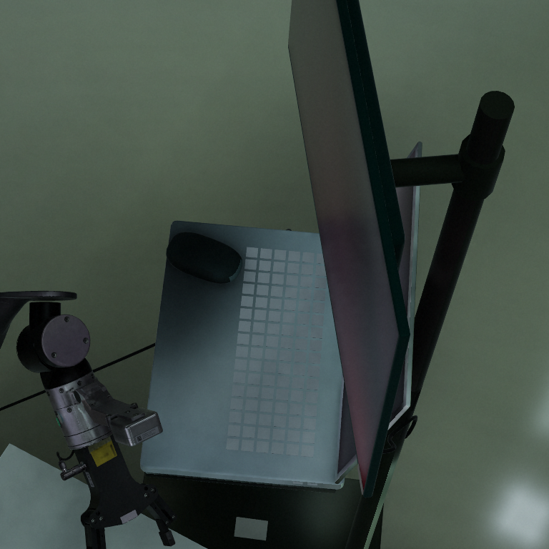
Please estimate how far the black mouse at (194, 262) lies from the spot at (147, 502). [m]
about 0.39 m
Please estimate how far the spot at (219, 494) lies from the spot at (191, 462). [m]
about 0.82 m
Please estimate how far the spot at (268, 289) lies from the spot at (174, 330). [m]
about 0.13 m
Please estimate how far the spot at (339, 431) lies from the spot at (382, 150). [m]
about 0.55 m
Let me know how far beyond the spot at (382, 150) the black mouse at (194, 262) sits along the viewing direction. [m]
about 0.55 m
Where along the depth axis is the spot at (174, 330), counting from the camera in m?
about 2.26 m
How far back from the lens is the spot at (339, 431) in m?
about 2.19 m
